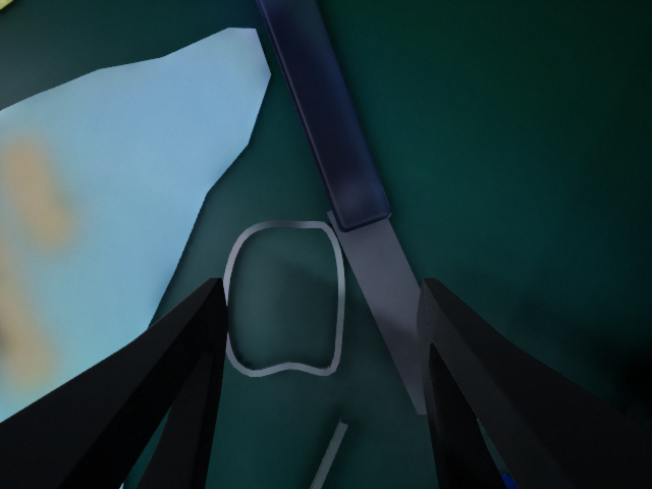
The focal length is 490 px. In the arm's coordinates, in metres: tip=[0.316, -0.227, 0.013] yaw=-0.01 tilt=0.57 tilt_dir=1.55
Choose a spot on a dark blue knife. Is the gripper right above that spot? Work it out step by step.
Dark blue knife: pixel (309, 31)
Where the gripper would land: (322, 281)
Gap right in the image: about -0.004 m
Gap up in the image: about 0.069 m
Image right, in the arm's axes = (cos(yaw), sin(yaw)) = (cos(-0.01), sin(-0.01)) = (1.000, -0.010)
Image up, in the arm's axes = (-sin(yaw), cos(yaw)) = (0.010, 1.000)
Move = gap right * image right + gap up * image up = -0.004 * (1.000, -0.010) + 0.069 * (0.010, 1.000) = (-0.003, 0.069) m
New position = tip + move = (0.316, -0.227) + (-0.003, 0.069) = (0.313, -0.158) m
Length of the move = sqrt((-0.003)^2 + 0.069^2) = 0.069 m
Lined up (within 0.02 m)? 0.069 >= 0.02, so no
